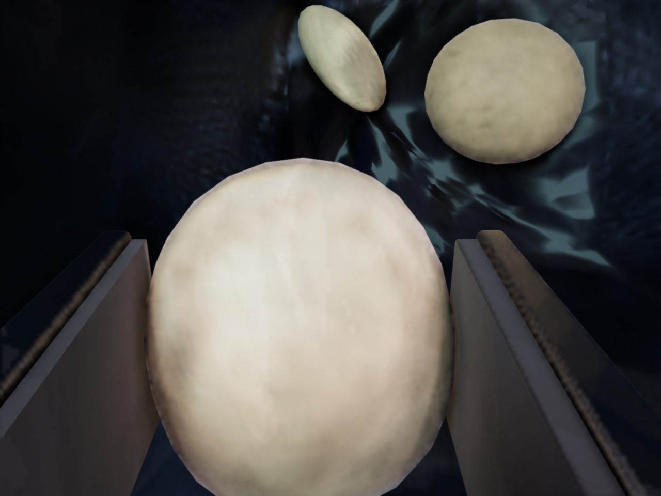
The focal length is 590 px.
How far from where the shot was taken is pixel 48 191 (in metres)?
0.116

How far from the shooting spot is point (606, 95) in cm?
16.0

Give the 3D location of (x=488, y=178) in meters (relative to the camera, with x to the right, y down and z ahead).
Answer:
(0.047, -0.021, 0.175)

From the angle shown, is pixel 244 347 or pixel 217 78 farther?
pixel 217 78

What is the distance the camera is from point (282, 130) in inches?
7.04

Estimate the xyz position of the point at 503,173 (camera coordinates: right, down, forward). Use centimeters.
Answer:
(5.0, -2.2, 17.2)

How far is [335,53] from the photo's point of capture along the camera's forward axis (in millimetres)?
168

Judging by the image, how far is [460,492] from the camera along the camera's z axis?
0.448 ft

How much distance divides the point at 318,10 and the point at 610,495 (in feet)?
0.517

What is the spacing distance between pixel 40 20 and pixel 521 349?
0.101 metres

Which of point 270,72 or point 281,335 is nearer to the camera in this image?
point 281,335

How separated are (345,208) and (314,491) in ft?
0.118

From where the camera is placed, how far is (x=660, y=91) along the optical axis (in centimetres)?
15.1

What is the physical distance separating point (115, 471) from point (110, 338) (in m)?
0.017

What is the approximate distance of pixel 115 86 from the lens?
12.9 centimetres

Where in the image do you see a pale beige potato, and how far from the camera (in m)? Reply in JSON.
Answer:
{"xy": [269, 388], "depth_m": 0.071}

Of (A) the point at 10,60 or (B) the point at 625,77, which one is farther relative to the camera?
(B) the point at 625,77

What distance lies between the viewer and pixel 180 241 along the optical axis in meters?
0.080
